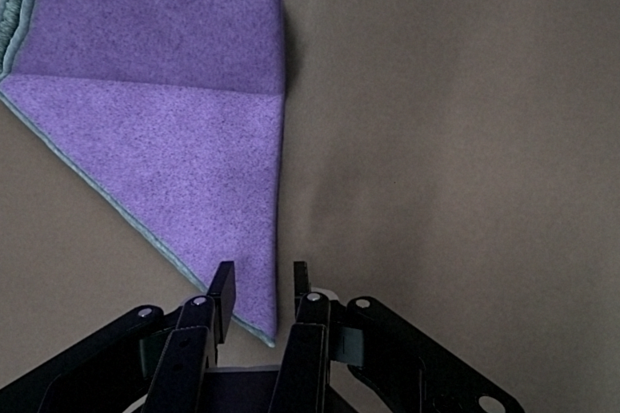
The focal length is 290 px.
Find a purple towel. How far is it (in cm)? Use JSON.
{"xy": [130, 90], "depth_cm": 16.4}
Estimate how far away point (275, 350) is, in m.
0.196
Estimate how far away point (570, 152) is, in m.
0.193
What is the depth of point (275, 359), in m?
0.197
